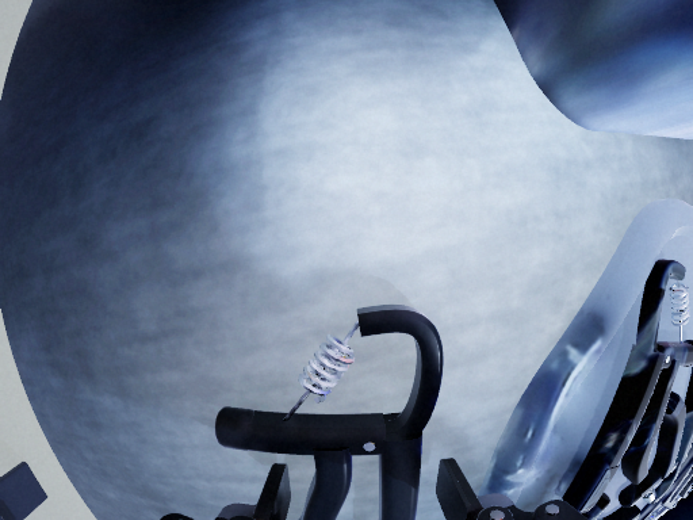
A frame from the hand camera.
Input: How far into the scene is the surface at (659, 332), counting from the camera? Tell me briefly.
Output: The surface at (659, 332) is at a depth of 107 mm.
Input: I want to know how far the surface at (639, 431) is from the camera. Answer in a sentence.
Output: The camera's distance to the surface at (639, 431) comes out to 101 mm.
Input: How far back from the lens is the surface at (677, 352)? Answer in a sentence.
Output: The camera's distance to the surface at (677, 352) comes out to 91 mm.
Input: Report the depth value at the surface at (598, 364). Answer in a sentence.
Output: In camera coordinates, the surface at (598, 364) has a depth of 109 mm.
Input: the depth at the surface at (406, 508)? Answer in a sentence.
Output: The distance from the camera to the surface at (406, 508) is 97 mm.
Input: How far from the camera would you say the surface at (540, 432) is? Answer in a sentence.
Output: Relative to the camera, the surface at (540, 432) sits at a depth of 103 mm.
